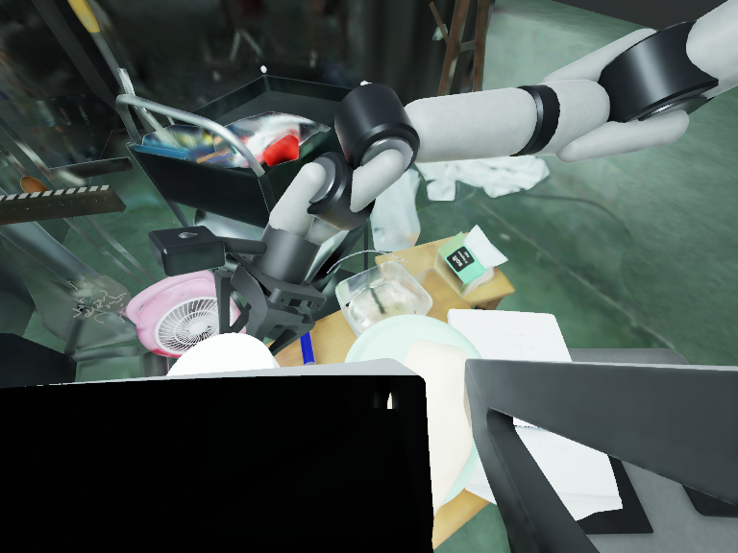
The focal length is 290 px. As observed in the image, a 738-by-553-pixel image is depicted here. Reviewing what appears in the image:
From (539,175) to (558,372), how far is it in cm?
165.1

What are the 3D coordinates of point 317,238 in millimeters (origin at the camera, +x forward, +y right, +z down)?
(287, -52, -38)

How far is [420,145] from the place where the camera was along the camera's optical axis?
24.9 centimetres

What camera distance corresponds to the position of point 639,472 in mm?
525

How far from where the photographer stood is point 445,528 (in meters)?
0.27

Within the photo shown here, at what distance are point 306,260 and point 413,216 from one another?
2.031ft

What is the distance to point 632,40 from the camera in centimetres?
27.7

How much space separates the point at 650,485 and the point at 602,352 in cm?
25.5

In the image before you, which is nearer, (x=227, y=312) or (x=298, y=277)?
(x=298, y=277)

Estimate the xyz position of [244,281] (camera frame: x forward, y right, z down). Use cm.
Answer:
(27.0, -11.7, 0.5)

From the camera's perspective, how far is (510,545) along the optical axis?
0.56 m

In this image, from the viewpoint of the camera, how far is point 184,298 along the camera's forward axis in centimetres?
71.1

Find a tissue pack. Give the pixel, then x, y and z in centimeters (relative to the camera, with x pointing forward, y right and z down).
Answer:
[461, 251], at (66.0, 21.4, -5.9)

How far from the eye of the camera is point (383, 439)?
3.9cm

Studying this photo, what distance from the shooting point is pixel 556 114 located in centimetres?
26.7

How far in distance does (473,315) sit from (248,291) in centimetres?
29.7

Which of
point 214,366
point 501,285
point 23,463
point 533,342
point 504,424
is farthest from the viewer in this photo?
point 501,285

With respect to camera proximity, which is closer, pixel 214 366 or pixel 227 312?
pixel 214 366
